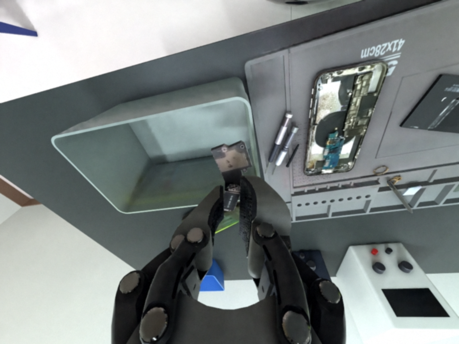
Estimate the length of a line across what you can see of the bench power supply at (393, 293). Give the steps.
Real span ≈ 19.9 cm
Edge pixels: (351, 311), (430, 279)
Span in the image = √((430 - 351)² + (311 - 279)²) = 85 px
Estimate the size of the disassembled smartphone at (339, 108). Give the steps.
Real span ≈ 14.3 cm
Edge pixels: (316, 175), (354, 65)
Span in the image = √((354 - 316)² + (175 - 65)²) = 116 px
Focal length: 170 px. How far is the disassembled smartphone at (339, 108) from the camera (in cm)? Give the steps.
Distance from the camera = focal length × real span / span in the image = 170 × 14.3 / 116 = 21.0 cm
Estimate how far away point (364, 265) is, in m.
0.362
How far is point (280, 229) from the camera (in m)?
0.086
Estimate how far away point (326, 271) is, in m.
0.382
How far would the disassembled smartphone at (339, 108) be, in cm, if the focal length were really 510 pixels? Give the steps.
Distance from the camera = focal length × real span / span in the image = 510 × 14.3 / 116 = 62.9 cm
